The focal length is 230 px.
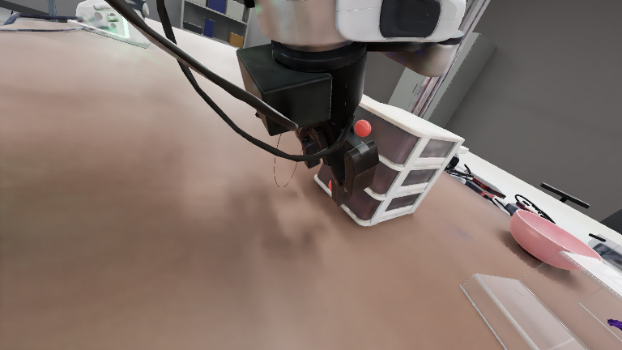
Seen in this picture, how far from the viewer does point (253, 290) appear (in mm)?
203

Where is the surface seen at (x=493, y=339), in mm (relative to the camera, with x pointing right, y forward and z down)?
(195, 246, 176)

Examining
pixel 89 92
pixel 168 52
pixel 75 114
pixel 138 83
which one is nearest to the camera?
pixel 168 52

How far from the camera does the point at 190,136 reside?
0.398m

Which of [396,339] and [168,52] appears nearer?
[168,52]

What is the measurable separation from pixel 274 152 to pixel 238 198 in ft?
0.494

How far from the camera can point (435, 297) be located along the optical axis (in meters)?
0.270

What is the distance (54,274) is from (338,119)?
239 millimetres

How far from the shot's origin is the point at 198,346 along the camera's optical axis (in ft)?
0.515

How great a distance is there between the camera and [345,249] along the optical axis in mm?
287

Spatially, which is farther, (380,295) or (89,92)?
(89,92)

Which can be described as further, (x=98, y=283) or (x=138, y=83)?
(x=138, y=83)

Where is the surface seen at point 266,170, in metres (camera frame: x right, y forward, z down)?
(-0.074, 0.387, -0.007)

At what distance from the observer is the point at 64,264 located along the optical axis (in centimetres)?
17.1

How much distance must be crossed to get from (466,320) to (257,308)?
0.762 ft

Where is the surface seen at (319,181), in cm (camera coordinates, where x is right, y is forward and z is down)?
(1.5, 40.1, 1.2)

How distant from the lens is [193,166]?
32.8cm

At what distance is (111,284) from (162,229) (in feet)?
0.199

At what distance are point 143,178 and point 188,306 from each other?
173mm

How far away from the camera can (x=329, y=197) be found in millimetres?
382

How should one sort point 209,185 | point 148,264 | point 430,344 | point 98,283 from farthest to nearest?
point 209,185 > point 430,344 > point 148,264 > point 98,283

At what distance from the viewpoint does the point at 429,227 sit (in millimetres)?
411

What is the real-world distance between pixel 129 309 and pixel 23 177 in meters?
0.186
